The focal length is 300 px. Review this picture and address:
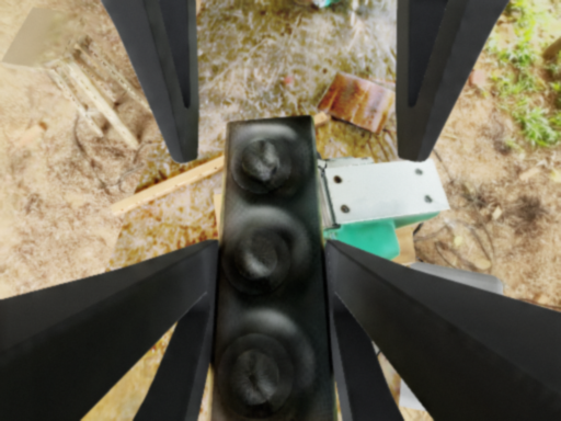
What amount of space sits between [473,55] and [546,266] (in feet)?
5.344

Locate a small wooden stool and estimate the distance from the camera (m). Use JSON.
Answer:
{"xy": [37, 48], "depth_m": 1.048}

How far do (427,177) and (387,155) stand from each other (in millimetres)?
177

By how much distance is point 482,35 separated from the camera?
6.4cm

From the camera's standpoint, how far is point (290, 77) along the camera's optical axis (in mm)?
618

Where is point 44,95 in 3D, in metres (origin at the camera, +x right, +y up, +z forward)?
(-1.197, 0.580, 1.535)

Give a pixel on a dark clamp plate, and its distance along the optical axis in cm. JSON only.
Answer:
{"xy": [282, 209], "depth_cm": 7.8}

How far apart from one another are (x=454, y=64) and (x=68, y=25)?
4.692 ft

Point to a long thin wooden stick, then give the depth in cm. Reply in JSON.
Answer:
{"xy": [146, 196], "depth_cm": 52.4}

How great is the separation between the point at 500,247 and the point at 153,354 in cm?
140.4

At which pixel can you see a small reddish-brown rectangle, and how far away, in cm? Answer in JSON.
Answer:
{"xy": [374, 102], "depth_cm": 59.4}

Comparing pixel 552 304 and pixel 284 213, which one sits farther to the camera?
pixel 552 304

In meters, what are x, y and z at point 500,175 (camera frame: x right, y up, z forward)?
(1.011, 0.159, 1.393)

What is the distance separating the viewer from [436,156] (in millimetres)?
1425

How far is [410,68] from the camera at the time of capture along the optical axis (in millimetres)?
88

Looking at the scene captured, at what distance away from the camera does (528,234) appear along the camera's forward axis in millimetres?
1309

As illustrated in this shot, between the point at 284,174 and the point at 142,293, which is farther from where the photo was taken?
the point at 284,174

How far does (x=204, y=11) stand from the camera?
0.674m

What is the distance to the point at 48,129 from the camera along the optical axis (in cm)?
147.4

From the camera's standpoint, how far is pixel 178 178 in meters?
0.535

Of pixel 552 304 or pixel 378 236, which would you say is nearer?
pixel 378 236
